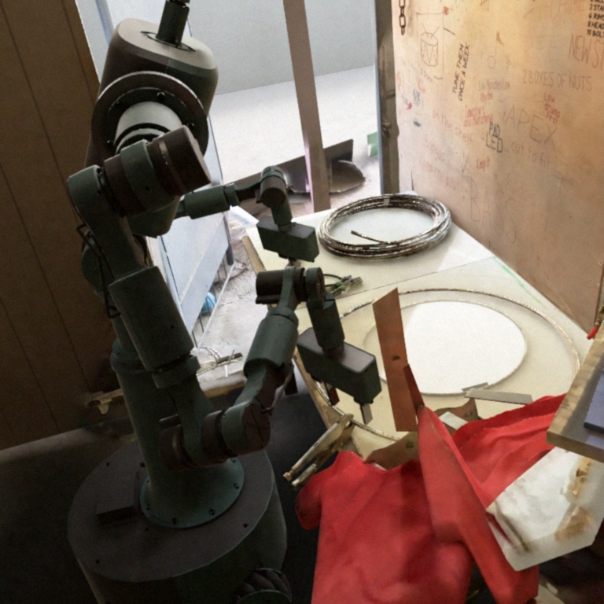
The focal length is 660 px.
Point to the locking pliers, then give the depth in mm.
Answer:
[342,436], 1189 mm

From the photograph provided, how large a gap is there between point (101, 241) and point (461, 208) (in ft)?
4.107

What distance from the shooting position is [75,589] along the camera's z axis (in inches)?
66.73

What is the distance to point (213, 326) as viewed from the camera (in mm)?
2671

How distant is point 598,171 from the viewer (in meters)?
1.234

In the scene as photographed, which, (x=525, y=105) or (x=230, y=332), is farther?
(x=230, y=332)

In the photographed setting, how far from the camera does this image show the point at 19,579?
5.733 ft

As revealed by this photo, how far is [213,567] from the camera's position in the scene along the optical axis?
139.9 centimetres

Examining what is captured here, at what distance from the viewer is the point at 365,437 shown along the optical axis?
1.194 metres

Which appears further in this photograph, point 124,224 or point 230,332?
point 230,332

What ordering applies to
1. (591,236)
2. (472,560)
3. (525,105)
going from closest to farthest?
1. (472,560)
2. (591,236)
3. (525,105)

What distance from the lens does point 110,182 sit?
0.760m

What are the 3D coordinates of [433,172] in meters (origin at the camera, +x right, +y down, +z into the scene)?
(0.385, -0.378, 1.935)

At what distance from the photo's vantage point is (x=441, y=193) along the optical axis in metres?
1.919

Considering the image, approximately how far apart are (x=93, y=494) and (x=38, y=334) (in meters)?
0.645

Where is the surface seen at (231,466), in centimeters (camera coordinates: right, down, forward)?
(-16.8, 39.3, 157.9)

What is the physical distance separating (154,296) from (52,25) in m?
1.191

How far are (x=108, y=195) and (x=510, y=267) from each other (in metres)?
1.144
